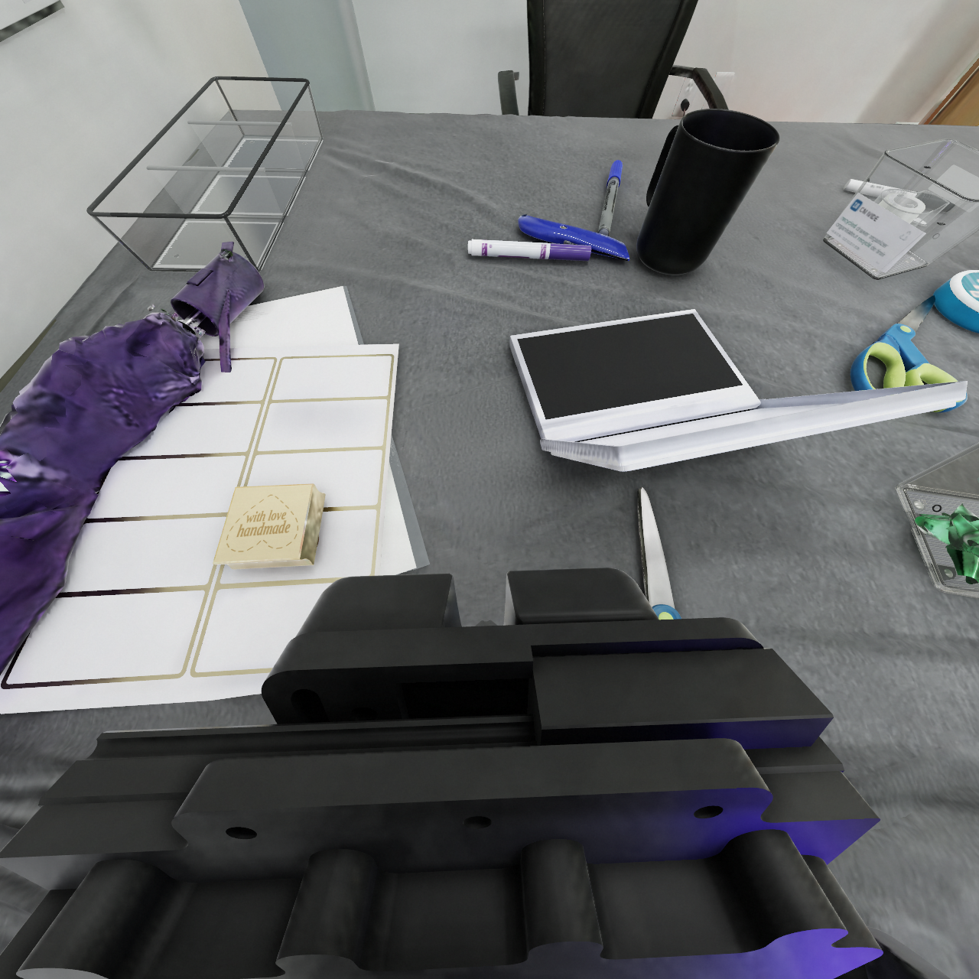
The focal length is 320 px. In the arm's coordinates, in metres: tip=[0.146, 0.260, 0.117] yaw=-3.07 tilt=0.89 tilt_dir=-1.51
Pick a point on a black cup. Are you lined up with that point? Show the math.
Black cup: at (694, 150)
Spot straight below the gripper: (485, 629)
Gap right in the image ≈ 0.187 m
Gap up in the image ≈ 0.364 m
Image right, in the arm's axes = (cos(yaw), sin(yaw)) = (cos(-3.07), sin(-3.07)) = (-0.997, -0.072)
Image up, in the arm's axes = (-sin(yaw), cos(yaw)) = (0.072, -0.997)
Move = gap right × image right + gap up × image up = 0.187 × (-0.997, -0.072) + 0.364 × (0.072, -0.997) = (-0.160, -0.376) m
Target = tip + move = (0.146, 0.260) + (-0.160, -0.376) = (-0.014, -0.116) m
Length of the move = √((-0.160)² + (-0.376)²) = 0.409 m
Lined up (within 0.02 m)? 0.409 ≥ 0.02, so no
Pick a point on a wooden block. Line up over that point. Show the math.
Wooden block: at (264, 525)
Spot straight below the gripper: (485, 629)
Gap right in the image ≈ -0.138 m
Gap up in the image ≈ 0.065 m
Image right, in the arm's axes = (cos(yaw), sin(yaw)) = (cos(-3.07), sin(-3.07)) = (-0.997, -0.072)
Image up, in the arm's axes = (-sin(yaw), cos(yaw)) = (0.072, -0.997)
Move = gap right × image right + gap up × image up = -0.138 × (-0.997, -0.072) + 0.065 × (0.072, -0.997) = (0.142, -0.055) m
Target = tip + move = (0.146, 0.260) + (0.142, -0.055) = (0.288, 0.205) m
Length of the move = √(0.142² + (-0.055)²) = 0.152 m
Already lined up (within 0.02 m)? 0.152 ≥ 0.02, so no
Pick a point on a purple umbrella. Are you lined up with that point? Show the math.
Purple umbrella: at (71, 440)
Spot straight below the gripper: (485, 629)
Gap right in the image ≈ -0.280 m
Gap up in the image ≈ 0.128 m
Image right, in the arm's axes = (cos(yaw), sin(yaw)) = (cos(-3.07), sin(-3.07)) = (-0.997, -0.072)
Image up, in the arm's axes = (-sin(yaw), cos(yaw)) = (0.072, -0.997)
Move = gap right × image right + gap up × image up = -0.280 × (-0.997, -0.072) + 0.128 × (0.072, -0.997) = (0.288, -0.107) m
Target = tip + move = (0.146, 0.260) + (0.288, -0.107) = (0.434, 0.153) m
Length of the move = √(0.288² + (-0.107)²) = 0.307 m
Lined up (within 0.02 m)? 0.307 ≥ 0.02, so no
